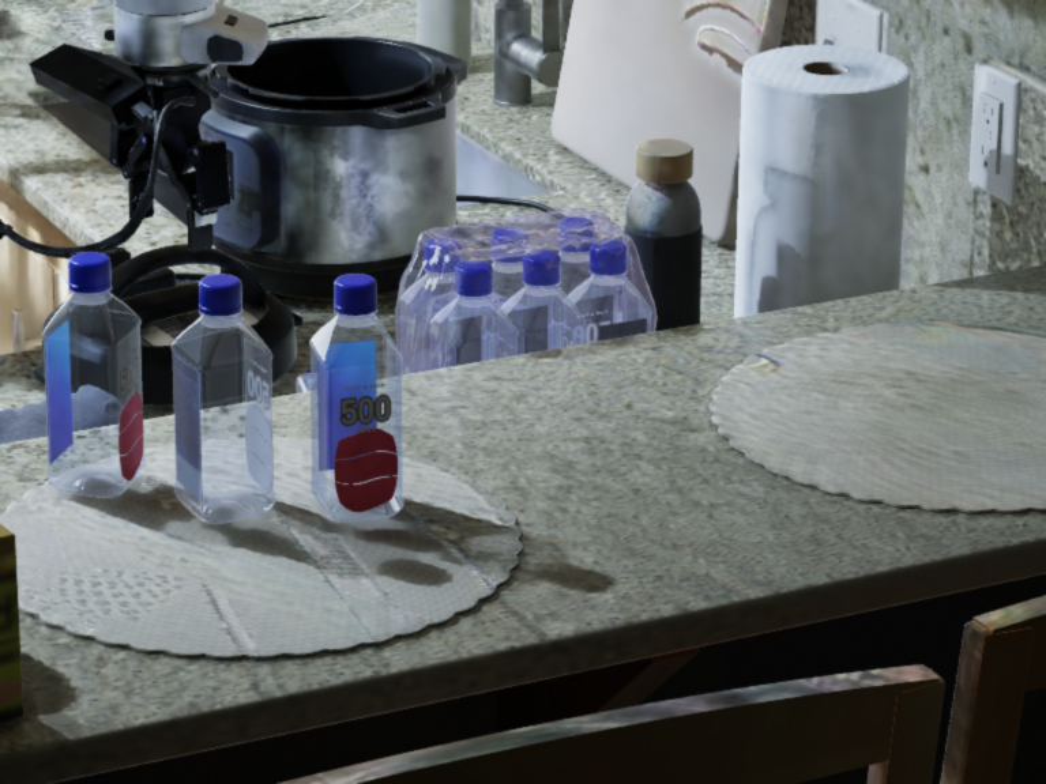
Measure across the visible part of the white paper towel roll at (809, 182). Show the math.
Real size ≈ 14.3 cm
Edge pixels: (738, 180), (904, 185)
Size in the image = √((904 - 738)² + (185 - 180)²) = 166 px
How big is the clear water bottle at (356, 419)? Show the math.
Real size ≈ 15.5 cm
Edge pixels: (355, 315), (357, 521)
Size in the image = √((357 - 355)² + (521 - 315)²) = 206 px
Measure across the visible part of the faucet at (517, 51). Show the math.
Real size ≈ 10.9 cm
Edge pixels: (516, 107), (518, 8)
Size in the image = √((518 - 516)² + (107 - 8)²) = 99 px
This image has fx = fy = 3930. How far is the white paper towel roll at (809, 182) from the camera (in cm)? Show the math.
Distance = focal length × real size / size in the image = 3930 × 14.3 / 166 = 338.5 cm
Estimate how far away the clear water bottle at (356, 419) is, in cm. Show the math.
Distance = focal length × real size / size in the image = 3930 × 15.5 / 206 = 295.7 cm
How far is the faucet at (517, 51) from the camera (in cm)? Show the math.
Distance = focal length × real size / size in the image = 3930 × 10.9 / 99 = 432.7 cm
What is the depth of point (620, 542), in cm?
286.8
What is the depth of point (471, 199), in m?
3.906
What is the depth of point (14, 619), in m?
2.571
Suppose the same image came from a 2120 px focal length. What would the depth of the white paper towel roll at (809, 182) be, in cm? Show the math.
Distance = focal length × real size / size in the image = 2120 × 14.3 / 166 = 182.6 cm
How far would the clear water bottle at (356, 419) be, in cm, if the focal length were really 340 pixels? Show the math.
Distance = focal length × real size / size in the image = 340 × 15.5 / 206 = 25.6 cm
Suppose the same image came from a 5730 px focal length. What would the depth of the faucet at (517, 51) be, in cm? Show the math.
Distance = focal length × real size / size in the image = 5730 × 10.9 / 99 = 630.9 cm
